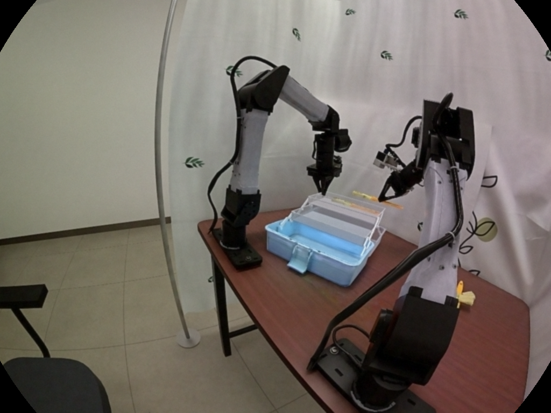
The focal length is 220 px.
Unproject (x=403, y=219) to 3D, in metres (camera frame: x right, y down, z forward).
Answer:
(0.452, 0.046, 0.675)

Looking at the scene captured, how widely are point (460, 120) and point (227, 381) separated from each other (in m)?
1.209

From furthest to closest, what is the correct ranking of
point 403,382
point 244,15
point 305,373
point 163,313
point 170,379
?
point 163,313
point 170,379
point 244,15
point 305,373
point 403,382

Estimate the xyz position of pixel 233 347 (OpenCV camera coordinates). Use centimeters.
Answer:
(-22.4, 74.7, 97.4)

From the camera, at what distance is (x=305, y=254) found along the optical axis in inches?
19.10

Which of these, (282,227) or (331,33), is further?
(331,33)

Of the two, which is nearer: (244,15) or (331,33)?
(244,15)

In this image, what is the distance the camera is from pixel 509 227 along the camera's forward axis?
0.355 m

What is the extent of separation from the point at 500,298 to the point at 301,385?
2.936ft

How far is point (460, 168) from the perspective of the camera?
0.219m

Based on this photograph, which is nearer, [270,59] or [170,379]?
[270,59]

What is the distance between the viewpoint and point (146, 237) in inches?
76.45

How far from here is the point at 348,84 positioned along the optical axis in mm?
742

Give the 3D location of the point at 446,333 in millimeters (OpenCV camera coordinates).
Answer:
(167, 124, 140)

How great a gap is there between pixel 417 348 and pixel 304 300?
0.872 feet

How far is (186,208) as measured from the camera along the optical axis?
68.9cm

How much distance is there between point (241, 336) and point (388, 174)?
1083 mm

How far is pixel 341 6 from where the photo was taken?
0.653 metres

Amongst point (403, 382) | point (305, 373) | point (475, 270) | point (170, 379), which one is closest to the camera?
point (403, 382)

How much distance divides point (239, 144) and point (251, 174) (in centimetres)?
7.5

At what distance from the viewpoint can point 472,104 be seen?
1.306 ft

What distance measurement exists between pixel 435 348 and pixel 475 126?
62.4 centimetres

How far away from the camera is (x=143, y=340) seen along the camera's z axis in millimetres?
883
